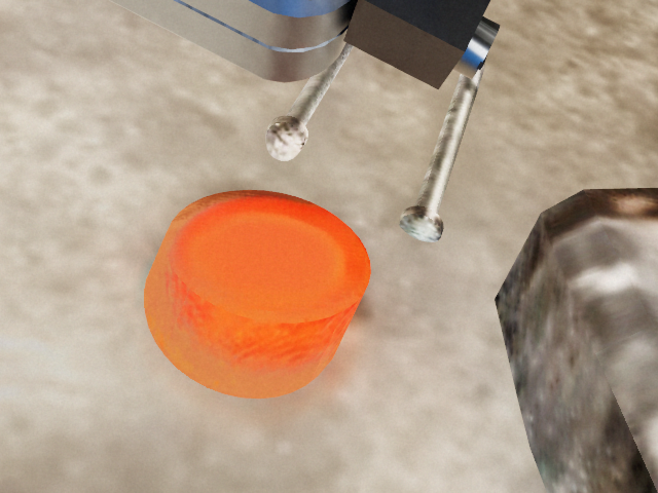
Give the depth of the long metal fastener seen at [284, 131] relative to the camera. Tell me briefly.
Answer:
0.228 m from the camera.
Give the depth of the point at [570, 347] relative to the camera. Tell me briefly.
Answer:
0.178 m from the camera.
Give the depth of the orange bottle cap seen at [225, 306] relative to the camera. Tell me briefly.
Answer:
0.180 m from the camera.
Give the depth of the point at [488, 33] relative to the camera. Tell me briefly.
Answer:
0.104 m from the camera.
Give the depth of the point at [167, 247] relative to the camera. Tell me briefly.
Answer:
0.192 m from the camera.
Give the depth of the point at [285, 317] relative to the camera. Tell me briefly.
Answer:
0.180 m from the camera.
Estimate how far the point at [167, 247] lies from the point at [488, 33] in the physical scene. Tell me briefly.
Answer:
Looks like 0.101 m.
